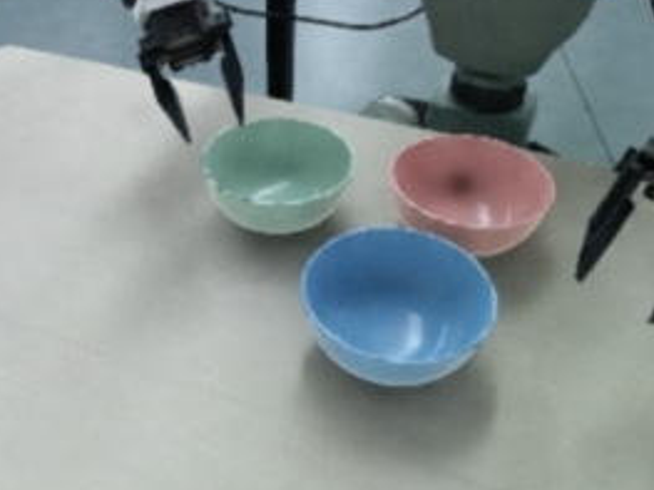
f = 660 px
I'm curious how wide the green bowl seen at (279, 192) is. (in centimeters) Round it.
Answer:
13 cm
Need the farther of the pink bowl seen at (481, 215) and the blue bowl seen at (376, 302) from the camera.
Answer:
the pink bowl
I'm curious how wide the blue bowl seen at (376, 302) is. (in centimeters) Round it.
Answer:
13 cm
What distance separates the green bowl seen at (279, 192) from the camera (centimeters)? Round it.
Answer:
62 cm
